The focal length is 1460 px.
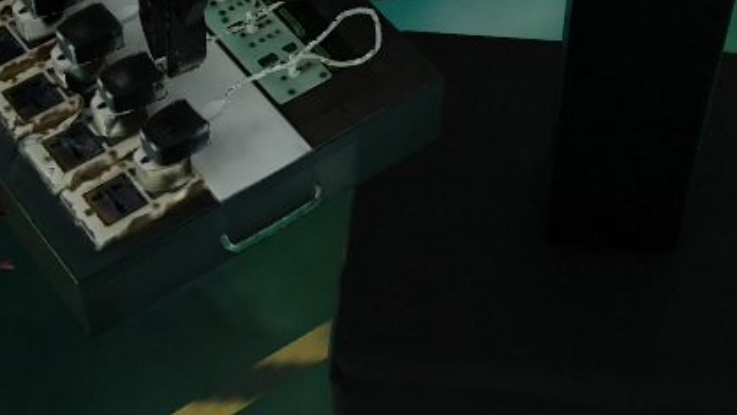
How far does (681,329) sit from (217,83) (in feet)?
2.340

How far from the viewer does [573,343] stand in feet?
5.715

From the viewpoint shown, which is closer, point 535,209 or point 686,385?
point 686,385

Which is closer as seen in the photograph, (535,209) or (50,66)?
(50,66)

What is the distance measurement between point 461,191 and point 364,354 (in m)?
0.267

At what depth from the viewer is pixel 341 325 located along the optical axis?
1777 mm

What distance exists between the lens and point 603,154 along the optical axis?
1667mm

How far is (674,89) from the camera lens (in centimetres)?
156.2

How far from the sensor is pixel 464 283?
179.7cm

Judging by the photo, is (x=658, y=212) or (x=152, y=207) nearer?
(x=152, y=207)

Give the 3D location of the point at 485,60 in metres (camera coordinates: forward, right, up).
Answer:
(2.007, 0.162, 0.202)

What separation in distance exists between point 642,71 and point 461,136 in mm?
424

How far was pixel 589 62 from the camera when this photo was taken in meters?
1.544

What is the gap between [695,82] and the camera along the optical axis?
154.9 cm

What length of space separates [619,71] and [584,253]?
1.099 feet

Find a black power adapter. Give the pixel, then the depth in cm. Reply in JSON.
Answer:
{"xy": [134, 92], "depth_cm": 124.7}

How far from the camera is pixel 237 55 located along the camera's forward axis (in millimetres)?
1351

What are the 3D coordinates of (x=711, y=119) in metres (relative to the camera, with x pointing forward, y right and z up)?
(1.935, 0.458, 0.118)
